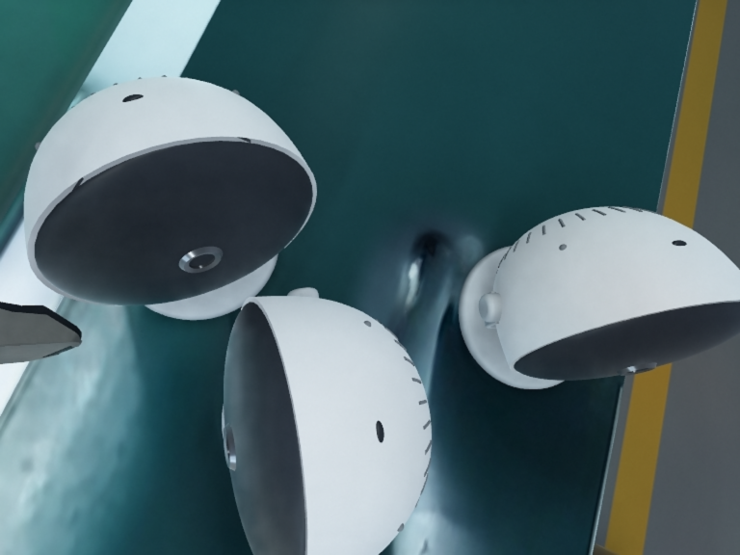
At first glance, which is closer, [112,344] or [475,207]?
[112,344]

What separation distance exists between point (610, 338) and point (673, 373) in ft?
4.117

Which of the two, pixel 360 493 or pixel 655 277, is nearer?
pixel 360 493

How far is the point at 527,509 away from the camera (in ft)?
0.976

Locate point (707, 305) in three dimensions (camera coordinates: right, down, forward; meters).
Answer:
(0.130, 0.011, 0.184)

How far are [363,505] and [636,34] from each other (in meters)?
0.435

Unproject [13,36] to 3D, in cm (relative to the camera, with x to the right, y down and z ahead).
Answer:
(-21.9, -14.8, 29.3)

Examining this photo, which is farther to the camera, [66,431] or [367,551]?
[66,431]

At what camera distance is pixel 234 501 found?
0.867 ft

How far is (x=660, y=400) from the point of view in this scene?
1201 mm

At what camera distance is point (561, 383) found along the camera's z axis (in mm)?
320

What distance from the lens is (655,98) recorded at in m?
0.391

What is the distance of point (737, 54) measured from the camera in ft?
4.987

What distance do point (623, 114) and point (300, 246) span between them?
28.1cm

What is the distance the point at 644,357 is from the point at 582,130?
0.725 ft

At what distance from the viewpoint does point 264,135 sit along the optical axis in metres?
0.175

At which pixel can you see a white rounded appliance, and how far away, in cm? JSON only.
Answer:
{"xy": [152, 229], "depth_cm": 16.9}

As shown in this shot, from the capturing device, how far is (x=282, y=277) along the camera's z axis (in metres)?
0.296
